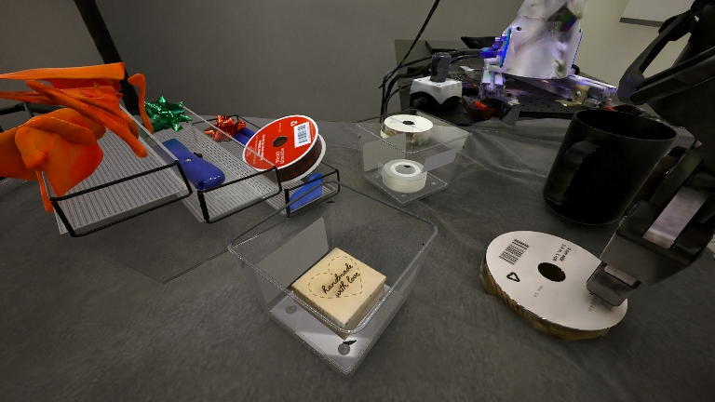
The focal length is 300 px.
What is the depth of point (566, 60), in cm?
60.9
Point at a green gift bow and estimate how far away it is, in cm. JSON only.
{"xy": [173, 110], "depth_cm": 40.1}
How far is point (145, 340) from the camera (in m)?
0.209
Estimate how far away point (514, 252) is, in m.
0.257
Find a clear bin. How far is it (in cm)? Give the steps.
Position in the image: (282, 238)
Opposite edges: (268, 215), (399, 307)
Apparent size = sqrt((399 - 268)**2 + (307 - 215)**2) = 160 px
Physical size ~ 10.8 cm
Distance = focal length * physical size / apparent size = 300 * 10.8 / 160 = 20.2 cm
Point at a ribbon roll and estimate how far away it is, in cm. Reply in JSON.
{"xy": [548, 297], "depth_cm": 22.0}
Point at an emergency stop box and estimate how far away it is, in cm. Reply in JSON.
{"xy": [424, 94], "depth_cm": 60.0}
